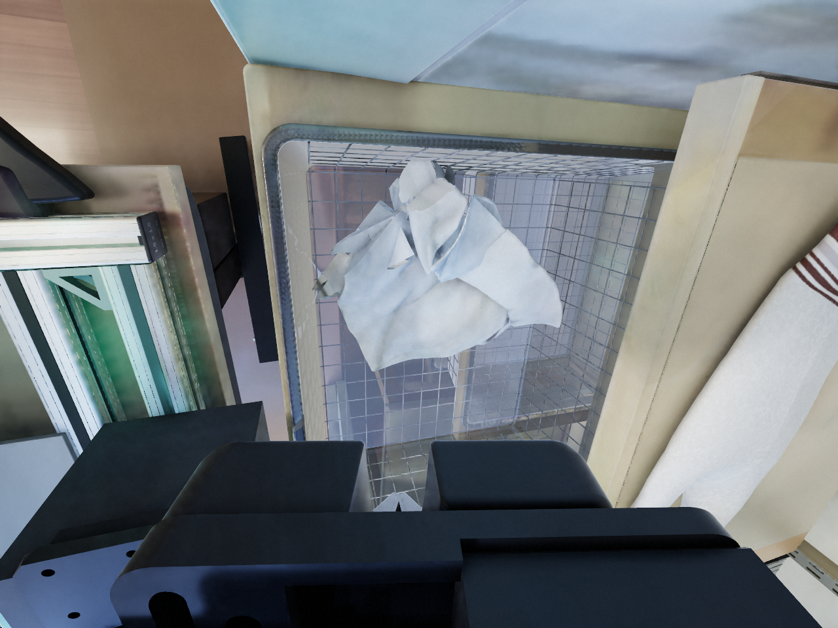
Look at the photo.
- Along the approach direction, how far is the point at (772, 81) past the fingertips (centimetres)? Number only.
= 15.1
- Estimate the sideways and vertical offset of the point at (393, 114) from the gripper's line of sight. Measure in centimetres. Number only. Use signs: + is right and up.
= -0.3, 16.2
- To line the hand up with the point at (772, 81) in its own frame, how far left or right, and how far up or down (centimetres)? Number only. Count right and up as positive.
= 23.6, 17.4
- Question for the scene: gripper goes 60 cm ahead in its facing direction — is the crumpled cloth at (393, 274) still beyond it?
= no
